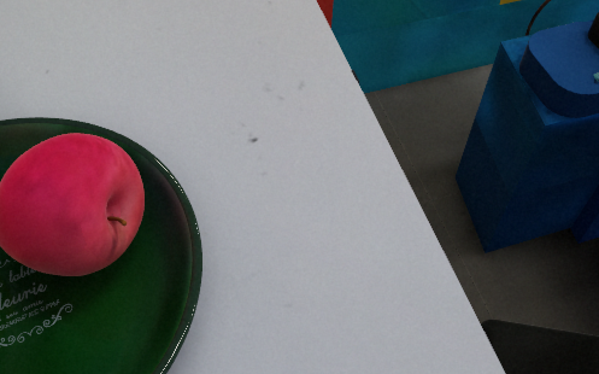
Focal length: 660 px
distance from camera to the spot at pixel (x=330, y=345): 0.363 m
distance from camera to the red round fruit at pixel (x=77, y=180): 0.323 m
nearer the camera, the spot at pixel (x=262, y=177) or the spot at pixel (x=439, y=357): the spot at pixel (x=439, y=357)
the red round fruit at pixel (x=77, y=180) ↔ the spot at pixel (x=445, y=56) distance: 1.005 m
distance camera to the spot at pixel (x=285, y=126): 0.456 m
the spot at pixel (x=445, y=56) camera distance: 1.223 m
